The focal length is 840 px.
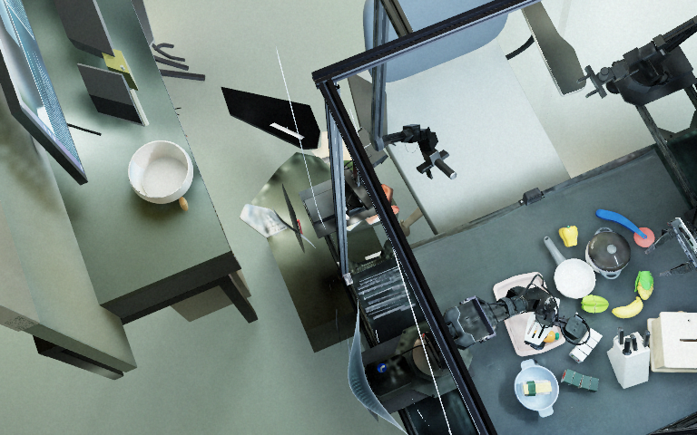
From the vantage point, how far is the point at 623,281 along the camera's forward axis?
7.915ft

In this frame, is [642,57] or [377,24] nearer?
[377,24]

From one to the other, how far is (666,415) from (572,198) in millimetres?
664

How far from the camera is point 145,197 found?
2.200m

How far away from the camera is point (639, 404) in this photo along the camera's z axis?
231.3 centimetres

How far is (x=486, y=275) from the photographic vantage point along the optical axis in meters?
2.424

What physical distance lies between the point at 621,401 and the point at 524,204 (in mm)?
617

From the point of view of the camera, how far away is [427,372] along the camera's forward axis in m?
2.230

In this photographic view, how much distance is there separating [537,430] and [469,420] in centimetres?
18.7

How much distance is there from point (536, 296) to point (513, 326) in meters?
0.306

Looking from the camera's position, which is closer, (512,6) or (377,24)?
(512,6)

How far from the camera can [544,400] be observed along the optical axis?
231.3 centimetres

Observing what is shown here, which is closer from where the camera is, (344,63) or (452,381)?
(344,63)

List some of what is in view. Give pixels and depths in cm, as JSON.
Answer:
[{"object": "toy cookware", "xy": [613, 246], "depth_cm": 235.4}, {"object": "white frying pan", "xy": [582, 276], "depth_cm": 241.5}, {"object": "yellow toy banana", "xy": [624, 313], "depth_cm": 235.4}, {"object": "round white container", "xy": [152, 167], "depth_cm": 230.2}]

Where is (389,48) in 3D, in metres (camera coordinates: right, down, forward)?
(0.060, -0.244, 1.211)

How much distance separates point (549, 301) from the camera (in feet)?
6.993

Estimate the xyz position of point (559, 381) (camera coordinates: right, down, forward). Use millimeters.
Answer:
(587, 458, 2334)

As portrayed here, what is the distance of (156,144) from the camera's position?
7.436ft
